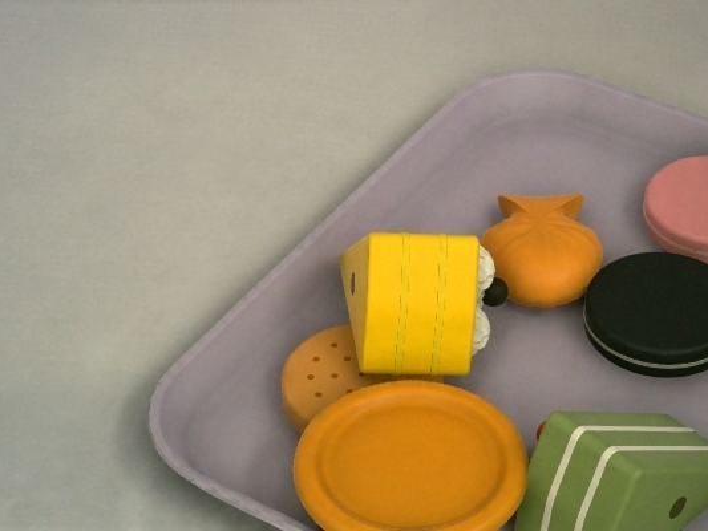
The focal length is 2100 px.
What distance is the black cookie at <679, 291> from the camera at?
631 mm
What's the distance from my viewpoint to the orange pastry at <529, 236>?
643 mm
Point <545, 94> is how far from the camera?
716 mm
Let me know the depth of point <43, 187>.
698 mm
